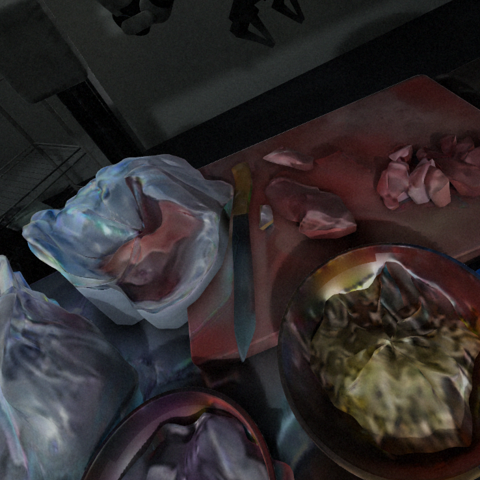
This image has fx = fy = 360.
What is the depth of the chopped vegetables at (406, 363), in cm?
29.9
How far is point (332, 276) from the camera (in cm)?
34.2
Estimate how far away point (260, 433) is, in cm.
27.7
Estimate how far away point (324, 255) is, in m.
0.398
